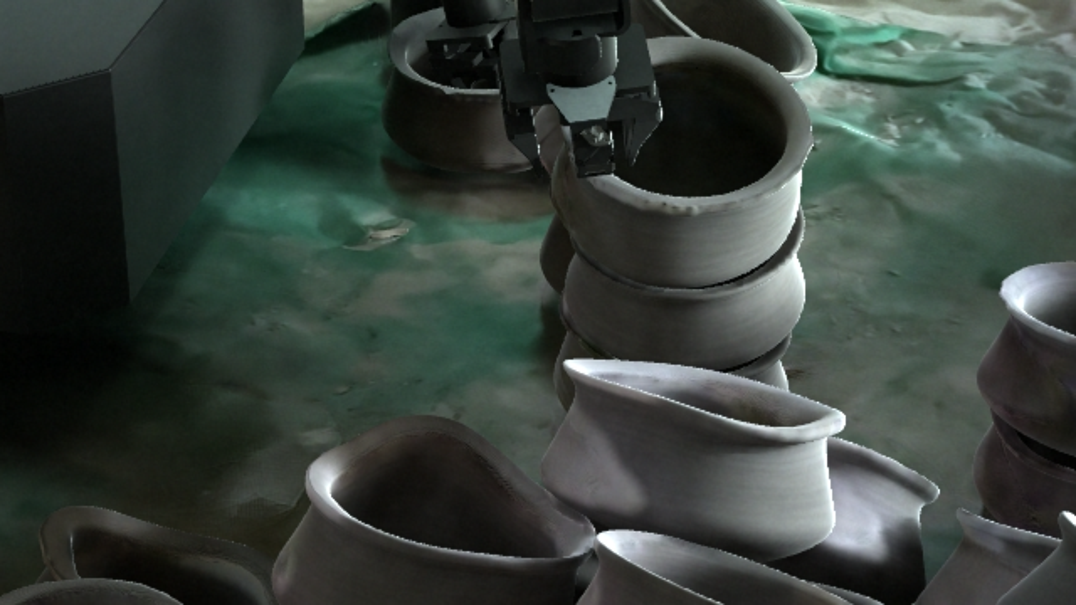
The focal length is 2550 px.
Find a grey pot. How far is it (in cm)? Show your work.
Location: (764, 506)
Edge pixels: (556, 432), (830, 484)
Size in pixels = sqrt((830 - 556)^2 + (484 - 432)^2) = 279 px
True size ≈ 17.1 cm
Distance = focal length * true size / size in pixels = 2550 * 17.1 / 279 = 156.3 cm
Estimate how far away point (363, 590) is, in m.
1.44
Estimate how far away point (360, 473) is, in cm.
154.7
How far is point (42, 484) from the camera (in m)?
1.90
